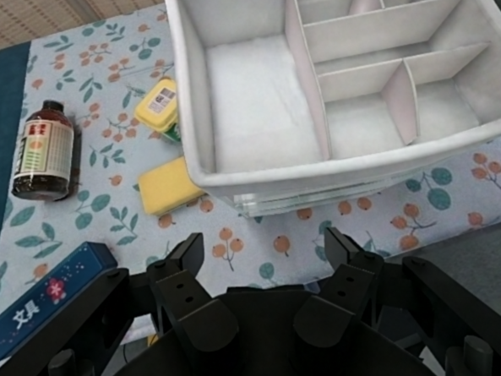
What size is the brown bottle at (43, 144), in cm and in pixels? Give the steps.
True size ~ 17.6 cm
Opposite edges: (38, 200), (47, 106)
Size in the image = sqrt((47 - 38)**2 + (200 - 106)**2) = 94 px
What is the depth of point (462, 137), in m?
0.121
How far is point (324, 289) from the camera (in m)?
0.067
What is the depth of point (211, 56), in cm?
18.6
